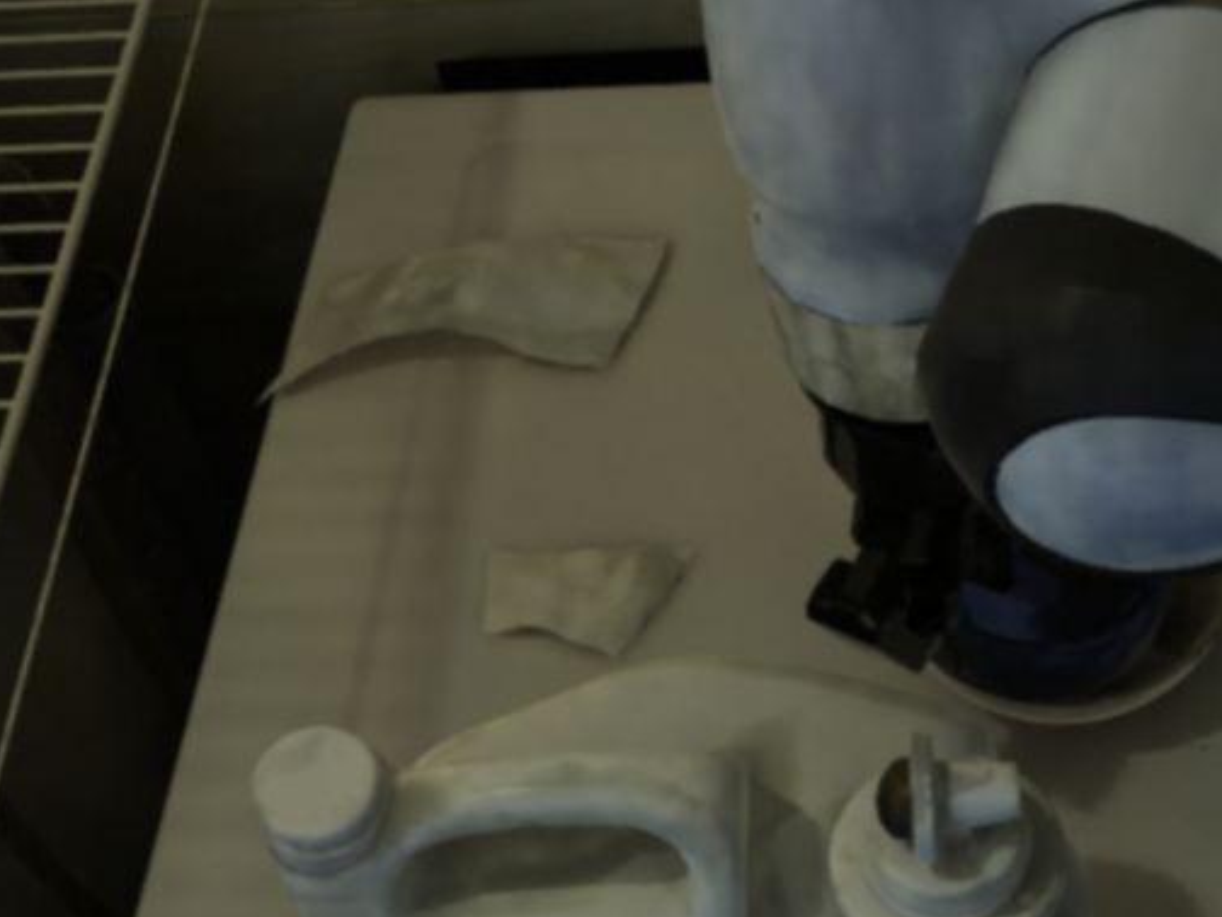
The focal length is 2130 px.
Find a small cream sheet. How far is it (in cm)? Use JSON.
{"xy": [585, 597], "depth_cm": 90.5}
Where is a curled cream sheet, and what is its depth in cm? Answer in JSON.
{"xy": [544, 302], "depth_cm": 100.1}
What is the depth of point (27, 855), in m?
1.076
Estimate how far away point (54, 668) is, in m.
1.408
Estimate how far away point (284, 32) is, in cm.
123.3
